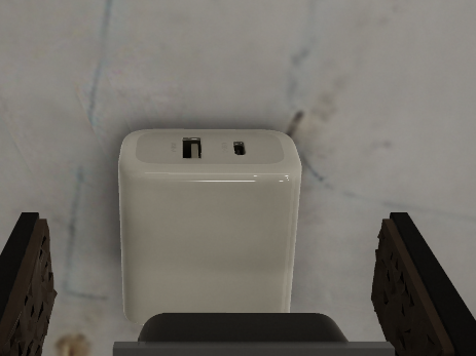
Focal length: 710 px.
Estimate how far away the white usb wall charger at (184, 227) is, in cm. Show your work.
True size ≈ 4.6 cm
Edges: (120, 227), (296, 227)
Size in the image = 296 - 120 = 176 px
Depth = focal length × true size / size in the image = 710 × 4.6 / 176 = 18.6 cm
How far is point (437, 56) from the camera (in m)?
0.192
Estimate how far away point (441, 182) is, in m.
0.208
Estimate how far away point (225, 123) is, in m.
0.199
